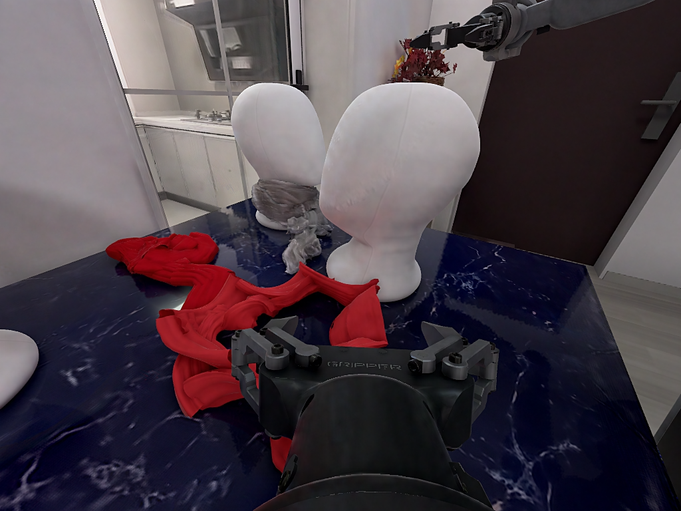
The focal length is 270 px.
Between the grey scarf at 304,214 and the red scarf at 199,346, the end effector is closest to the red scarf.
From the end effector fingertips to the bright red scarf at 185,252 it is 37 centimeters.
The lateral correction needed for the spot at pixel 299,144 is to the left.
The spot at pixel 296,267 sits 25 centimeters from the gripper's fingertips.
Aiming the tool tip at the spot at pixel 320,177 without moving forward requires 8 centimeters to the left and 19 centimeters up.
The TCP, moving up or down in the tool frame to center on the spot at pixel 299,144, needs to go 25 centimeters up.
